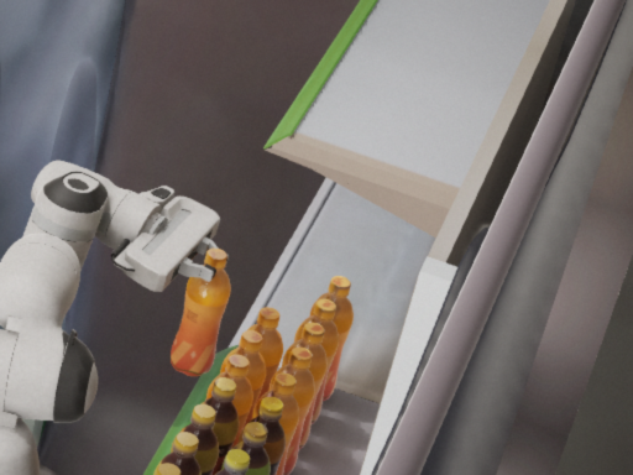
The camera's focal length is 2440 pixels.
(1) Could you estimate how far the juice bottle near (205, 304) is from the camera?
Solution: 355 cm.
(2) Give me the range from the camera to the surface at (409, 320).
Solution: 251 cm.
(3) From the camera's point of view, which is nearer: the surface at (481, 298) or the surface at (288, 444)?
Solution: The surface at (481, 298).
